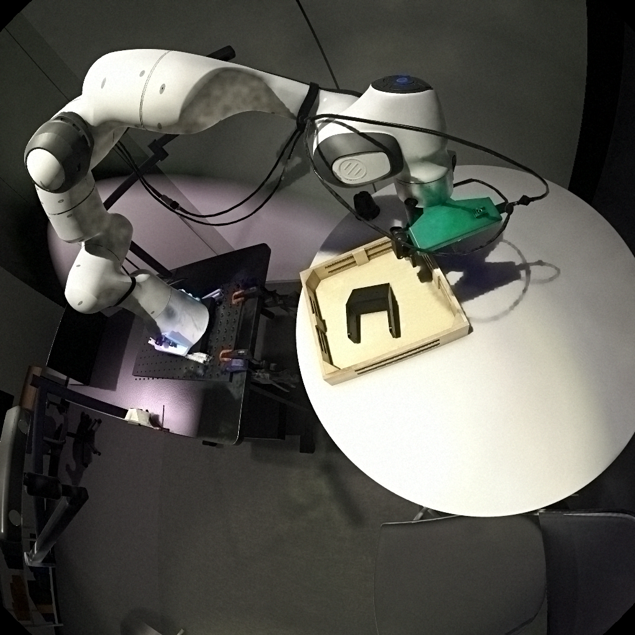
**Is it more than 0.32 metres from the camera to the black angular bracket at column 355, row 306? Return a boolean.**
true

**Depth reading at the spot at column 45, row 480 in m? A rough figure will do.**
approximately 0.22 metres

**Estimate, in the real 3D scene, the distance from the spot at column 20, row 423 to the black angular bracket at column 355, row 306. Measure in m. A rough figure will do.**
approximately 0.61 metres

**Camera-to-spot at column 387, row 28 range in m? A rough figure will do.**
approximately 0.60 metres

